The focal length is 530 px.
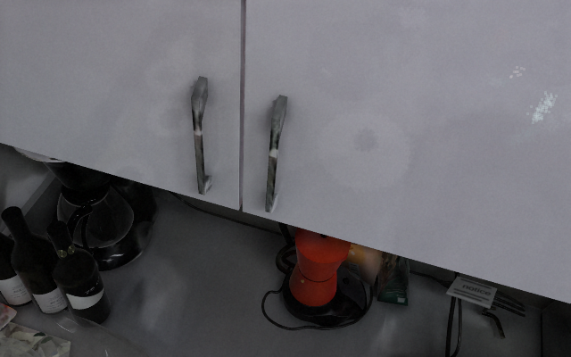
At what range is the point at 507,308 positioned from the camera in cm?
114.0

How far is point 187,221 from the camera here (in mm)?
1246

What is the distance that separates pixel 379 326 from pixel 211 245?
0.407m

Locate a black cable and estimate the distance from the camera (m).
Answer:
(451, 322), 1.005 m

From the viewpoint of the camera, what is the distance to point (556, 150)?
1.524ft

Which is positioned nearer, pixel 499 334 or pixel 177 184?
pixel 177 184

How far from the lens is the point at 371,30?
17.04 inches

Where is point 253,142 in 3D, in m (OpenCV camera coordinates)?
(-0.034, -0.039, 0.569)

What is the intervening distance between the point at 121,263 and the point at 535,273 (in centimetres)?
84.8

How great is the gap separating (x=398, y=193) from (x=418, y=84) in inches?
5.59

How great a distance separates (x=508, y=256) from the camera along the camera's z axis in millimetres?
583

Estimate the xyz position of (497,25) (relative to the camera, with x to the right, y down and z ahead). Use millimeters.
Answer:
(159, -115, 399)

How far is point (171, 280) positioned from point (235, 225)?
200 millimetres

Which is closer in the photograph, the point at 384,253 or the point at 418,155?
the point at 418,155

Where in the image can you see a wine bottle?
(91,302)

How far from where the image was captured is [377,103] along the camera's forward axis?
1.586 ft

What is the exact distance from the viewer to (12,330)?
1.040 metres

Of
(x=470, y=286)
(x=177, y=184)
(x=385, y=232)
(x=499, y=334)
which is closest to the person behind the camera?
(x=385, y=232)

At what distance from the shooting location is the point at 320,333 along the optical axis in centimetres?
108.9
